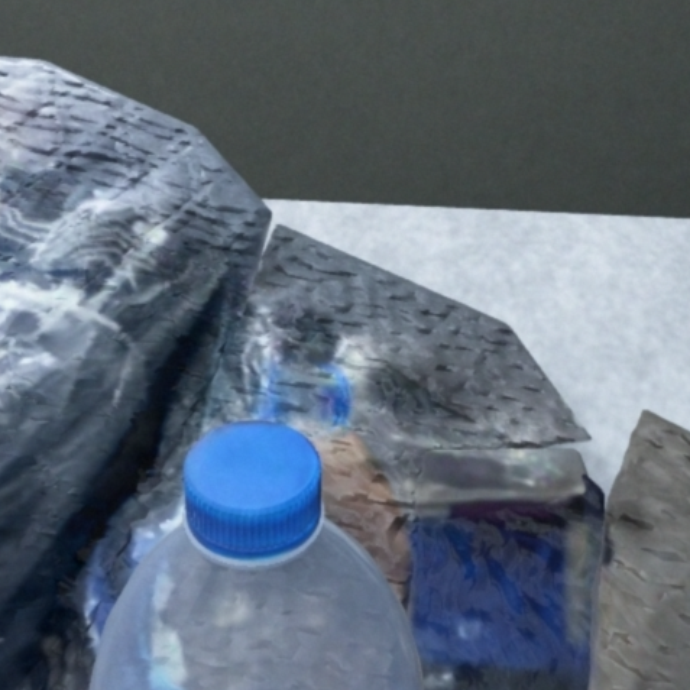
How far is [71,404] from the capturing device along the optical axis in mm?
566

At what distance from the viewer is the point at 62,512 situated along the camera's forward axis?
54.5 centimetres

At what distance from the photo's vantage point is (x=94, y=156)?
741 millimetres

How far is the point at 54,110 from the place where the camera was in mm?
763

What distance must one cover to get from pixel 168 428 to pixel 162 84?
83.8 cm

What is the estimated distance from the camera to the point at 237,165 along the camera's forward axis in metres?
1.454

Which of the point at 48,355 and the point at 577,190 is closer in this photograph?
the point at 48,355

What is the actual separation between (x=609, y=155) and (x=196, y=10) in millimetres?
548

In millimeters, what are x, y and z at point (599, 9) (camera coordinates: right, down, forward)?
(302, -397, 1312)

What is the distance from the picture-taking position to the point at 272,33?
134.6 centimetres

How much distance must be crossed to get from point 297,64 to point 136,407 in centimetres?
84.2

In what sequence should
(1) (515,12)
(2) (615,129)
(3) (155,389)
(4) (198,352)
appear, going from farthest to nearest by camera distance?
(2) (615,129)
(1) (515,12)
(4) (198,352)
(3) (155,389)

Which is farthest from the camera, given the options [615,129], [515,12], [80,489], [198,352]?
[615,129]

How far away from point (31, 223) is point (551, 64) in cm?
83.6

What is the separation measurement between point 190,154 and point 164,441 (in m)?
0.216

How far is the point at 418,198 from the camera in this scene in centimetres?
147.4

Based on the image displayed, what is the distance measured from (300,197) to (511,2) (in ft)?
1.214

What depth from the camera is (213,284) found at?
70.3 centimetres

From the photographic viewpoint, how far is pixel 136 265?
2.264ft

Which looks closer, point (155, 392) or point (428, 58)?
point (155, 392)

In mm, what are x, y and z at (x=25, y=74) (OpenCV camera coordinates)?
(-229, -194, 808)

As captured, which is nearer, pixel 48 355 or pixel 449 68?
pixel 48 355

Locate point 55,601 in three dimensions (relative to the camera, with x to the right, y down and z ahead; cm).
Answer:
(-13.8, 12.2, 52.8)
